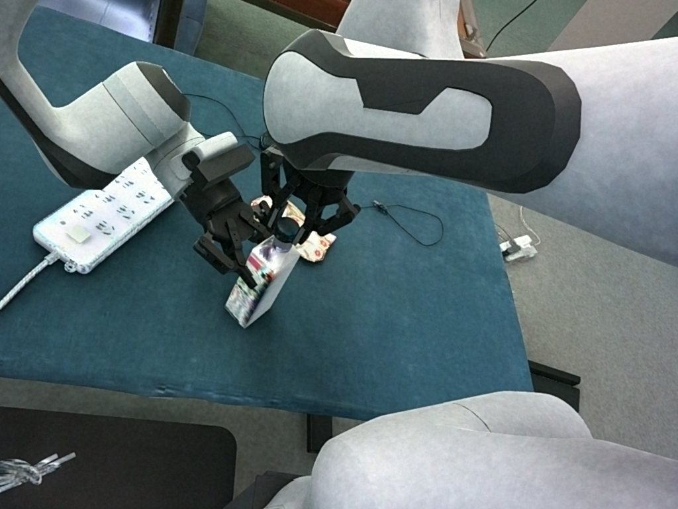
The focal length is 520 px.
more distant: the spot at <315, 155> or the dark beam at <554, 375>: the dark beam at <554, 375>
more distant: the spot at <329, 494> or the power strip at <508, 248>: the power strip at <508, 248>
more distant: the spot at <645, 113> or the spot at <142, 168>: the spot at <142, 168>
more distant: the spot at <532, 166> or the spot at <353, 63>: the spot at <353, 63>
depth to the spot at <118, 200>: 80.0 centimeters
